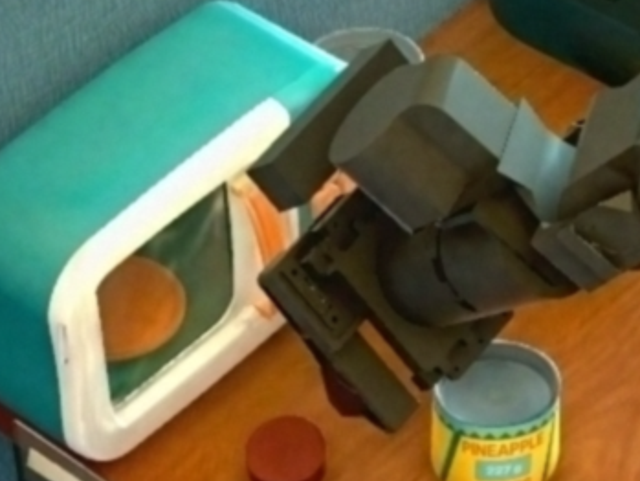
Compare the depth of point (607, 0) and point (299, 153). Which is farther?
Point (607, 0).

Along the viewing direction, how far away is point (261, 322)?
149 centimetres.

Please report the distance between the lens and the dark red disc at (290, 454).
143 centimetres.

what depth is the pineapple can at (514, 432) at
139 centimetres.

Work out how far point (490, 379) is from the camera's viewpoint.
143 centimetres.

what depth is point (331, 24) at
161 centimetres.

What's the camera's distance to point (79, 109)?
142 centimetres.

does point (450, 316) exceed 200 centimetres in distance from the camera
Write 1 for yes and 0 for no.
0

